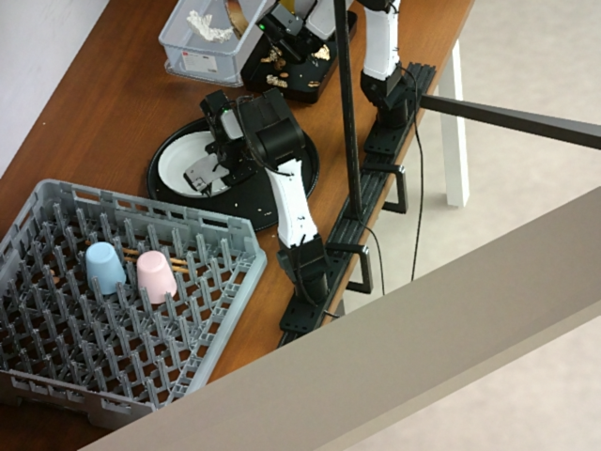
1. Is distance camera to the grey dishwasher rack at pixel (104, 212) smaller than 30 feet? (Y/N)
Y
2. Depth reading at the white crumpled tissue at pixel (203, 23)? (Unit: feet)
15.8
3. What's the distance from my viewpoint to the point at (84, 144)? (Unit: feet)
15.3
